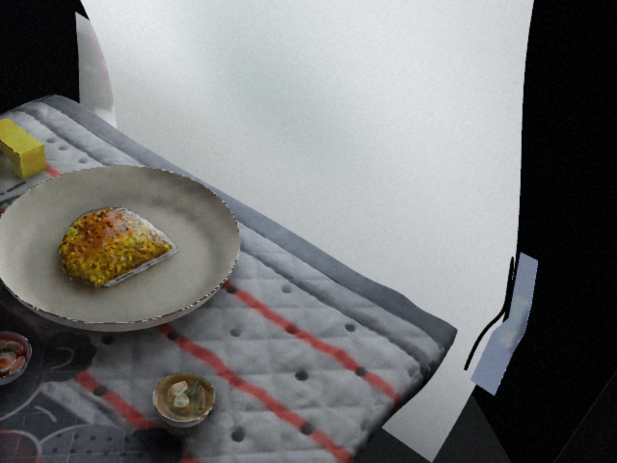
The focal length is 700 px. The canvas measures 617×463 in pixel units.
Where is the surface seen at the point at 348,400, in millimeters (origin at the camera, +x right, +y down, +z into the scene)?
(30, 125, 520)

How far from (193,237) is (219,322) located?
0.101m

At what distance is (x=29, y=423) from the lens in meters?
0.470

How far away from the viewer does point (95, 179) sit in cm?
65.1

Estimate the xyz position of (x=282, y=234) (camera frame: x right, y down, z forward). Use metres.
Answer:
(-0.024, 0.003, 0.654)

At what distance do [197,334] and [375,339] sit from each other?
0.471 feet

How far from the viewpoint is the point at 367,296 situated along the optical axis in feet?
1.991

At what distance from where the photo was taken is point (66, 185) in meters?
0.637

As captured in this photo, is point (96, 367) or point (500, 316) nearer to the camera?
point (96, 367)

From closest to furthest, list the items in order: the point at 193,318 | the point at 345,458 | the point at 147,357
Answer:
1. the point at 345,458
2. the point at 147,357
3. the point at 193,318

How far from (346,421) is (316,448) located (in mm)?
33

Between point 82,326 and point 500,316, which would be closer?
point 82,326

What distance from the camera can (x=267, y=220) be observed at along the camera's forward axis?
0.666 m

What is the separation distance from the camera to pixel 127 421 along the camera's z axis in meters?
0.482

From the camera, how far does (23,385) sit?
19.37 inches

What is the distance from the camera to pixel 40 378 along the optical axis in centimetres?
49.8

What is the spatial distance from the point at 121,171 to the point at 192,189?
6.8cm
